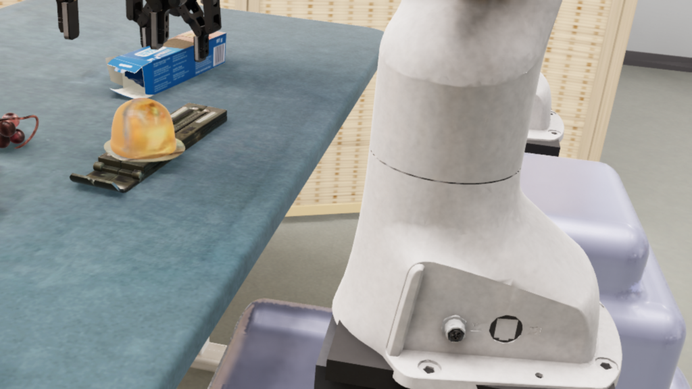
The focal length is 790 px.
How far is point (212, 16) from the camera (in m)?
1.079
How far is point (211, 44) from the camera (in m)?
1.198
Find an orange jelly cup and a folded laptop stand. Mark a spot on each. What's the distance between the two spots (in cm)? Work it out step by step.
Orange jelly cup: at (150, 136), depth ≈ 83.8 cm
Folded laptop stand: at (117, 178), depth ≈ 82.8 cm
Offset in the image plane ≈ 5.5 cm
Depth offset = 83.8 − 82.8 = 1.0 cm
Total distance = √(offset in the image plane² + depth offset²) = √(5.5² + 1.0²) = 5.6 cm
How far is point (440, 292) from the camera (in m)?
0.542
